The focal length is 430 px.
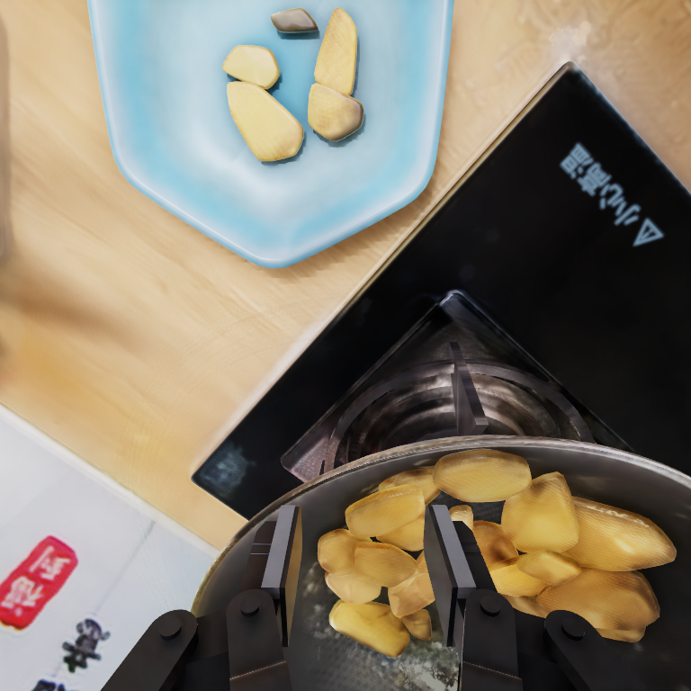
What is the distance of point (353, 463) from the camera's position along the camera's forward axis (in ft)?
0.602

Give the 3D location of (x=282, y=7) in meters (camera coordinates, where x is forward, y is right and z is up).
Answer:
(0.249, -0.036, 0.196)

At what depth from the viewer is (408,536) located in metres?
0.295

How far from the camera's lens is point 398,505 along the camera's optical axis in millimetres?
261

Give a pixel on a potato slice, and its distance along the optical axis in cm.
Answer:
(418,592), 32.0 cm

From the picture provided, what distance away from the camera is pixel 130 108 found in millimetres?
259

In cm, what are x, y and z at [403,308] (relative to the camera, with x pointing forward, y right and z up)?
(31.0, 4.2, 2.7)

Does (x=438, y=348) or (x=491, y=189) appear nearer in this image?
(x=491, y=189)

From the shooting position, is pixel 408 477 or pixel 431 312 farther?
pixel 431 312

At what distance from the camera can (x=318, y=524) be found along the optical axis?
0.277 meters

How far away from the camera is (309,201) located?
0.926 feet

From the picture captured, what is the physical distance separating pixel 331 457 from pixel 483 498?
4.50 inches

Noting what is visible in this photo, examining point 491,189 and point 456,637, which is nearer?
point 456,637

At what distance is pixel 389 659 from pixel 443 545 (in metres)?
0.269

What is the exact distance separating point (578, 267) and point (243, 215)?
0.226m

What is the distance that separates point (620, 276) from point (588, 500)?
147 millimetres

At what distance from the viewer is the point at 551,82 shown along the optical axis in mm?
250

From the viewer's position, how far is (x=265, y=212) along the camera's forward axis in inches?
11.26
